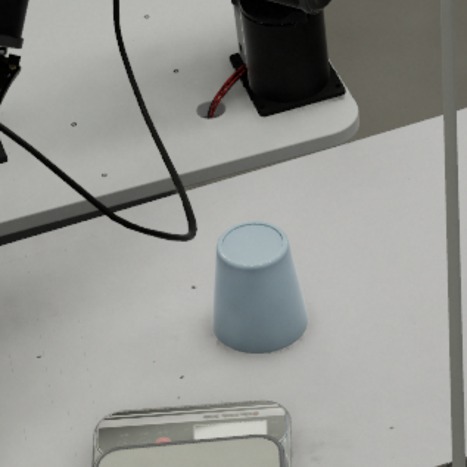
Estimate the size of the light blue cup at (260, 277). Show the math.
Actual size ≈ 10.2 cm
Edges: (260, 220), (260, 353)
Size in the image = 353 - 220 = 133 px
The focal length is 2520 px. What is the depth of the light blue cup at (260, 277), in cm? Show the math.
Depth = focal length * actual size / size in the image = 2520 * 10.2 / 133 = 193.3 cm
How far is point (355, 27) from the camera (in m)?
3.557
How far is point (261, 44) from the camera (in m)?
2.157
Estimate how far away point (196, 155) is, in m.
2.153
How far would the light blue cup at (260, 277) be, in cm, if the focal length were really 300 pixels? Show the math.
Depth = focal length * actual size / size in the image = 300 * 10.2 / 133 = 23.0 cm
